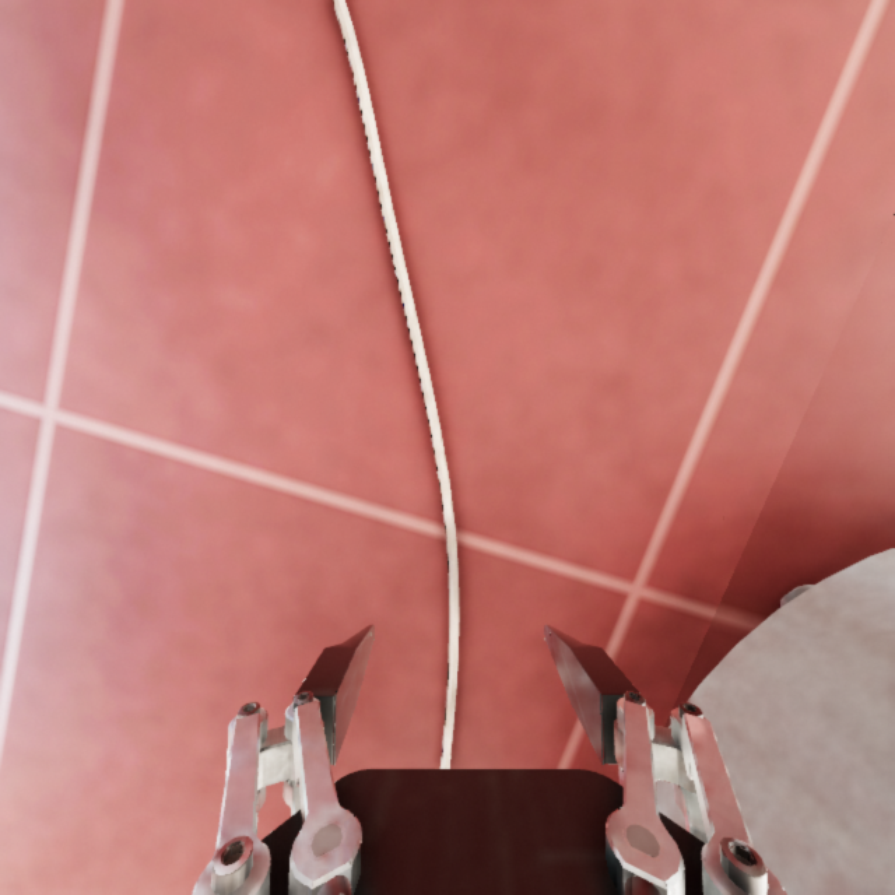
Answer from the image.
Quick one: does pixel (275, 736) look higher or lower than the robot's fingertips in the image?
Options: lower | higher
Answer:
lower
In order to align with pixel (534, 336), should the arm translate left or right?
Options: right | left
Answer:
right
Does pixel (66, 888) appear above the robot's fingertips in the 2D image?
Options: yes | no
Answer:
no
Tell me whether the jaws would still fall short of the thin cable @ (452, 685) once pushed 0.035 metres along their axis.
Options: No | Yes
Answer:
Yes
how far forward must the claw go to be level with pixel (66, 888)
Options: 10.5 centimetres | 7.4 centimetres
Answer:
10.5 centimetres
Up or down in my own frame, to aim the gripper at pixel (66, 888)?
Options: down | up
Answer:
down
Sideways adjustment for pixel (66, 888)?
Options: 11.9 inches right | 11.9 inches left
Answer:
11.9 inches left
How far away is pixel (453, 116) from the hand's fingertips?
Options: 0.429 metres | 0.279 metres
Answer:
0.279 metres
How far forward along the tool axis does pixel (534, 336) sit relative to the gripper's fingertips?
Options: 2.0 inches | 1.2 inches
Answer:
1.2 inches
